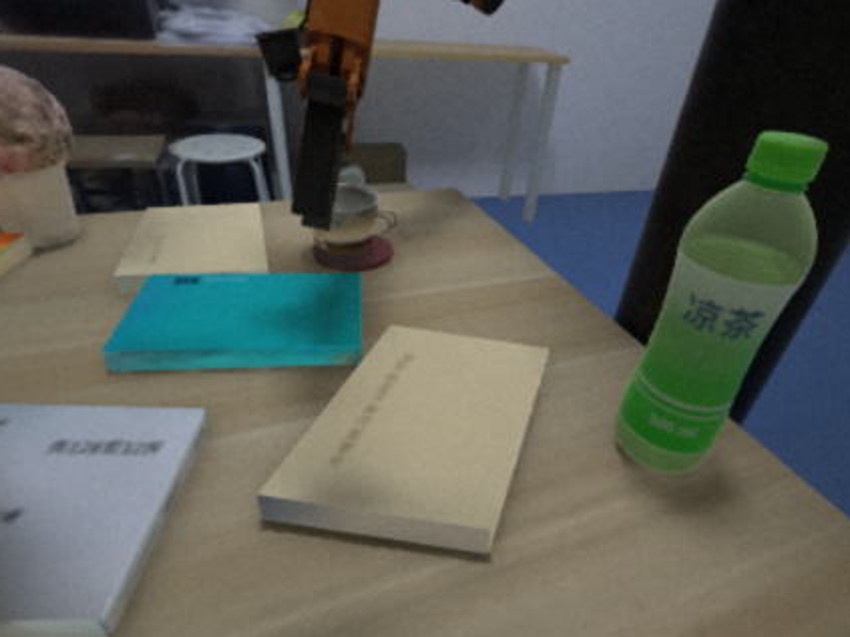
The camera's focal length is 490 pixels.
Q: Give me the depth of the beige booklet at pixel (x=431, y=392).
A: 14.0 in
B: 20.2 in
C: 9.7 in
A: A
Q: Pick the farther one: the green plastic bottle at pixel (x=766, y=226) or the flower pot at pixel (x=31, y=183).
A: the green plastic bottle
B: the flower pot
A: B
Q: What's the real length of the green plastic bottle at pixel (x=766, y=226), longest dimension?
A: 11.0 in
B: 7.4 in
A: B
